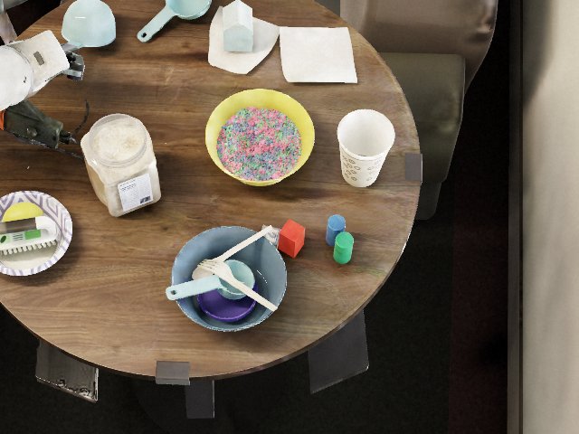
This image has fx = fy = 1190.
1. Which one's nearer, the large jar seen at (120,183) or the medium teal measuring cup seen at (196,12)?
the large jar
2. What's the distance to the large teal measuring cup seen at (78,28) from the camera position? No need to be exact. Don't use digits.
seven feet
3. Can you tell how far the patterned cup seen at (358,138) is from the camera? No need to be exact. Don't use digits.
six feet
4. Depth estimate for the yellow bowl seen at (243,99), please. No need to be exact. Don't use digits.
six feet
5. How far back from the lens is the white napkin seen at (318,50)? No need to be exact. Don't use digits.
seven feet
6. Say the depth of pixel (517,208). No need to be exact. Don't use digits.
ten feet
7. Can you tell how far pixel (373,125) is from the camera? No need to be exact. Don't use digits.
six feet
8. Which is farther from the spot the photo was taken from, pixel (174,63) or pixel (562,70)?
pixel (562,70)
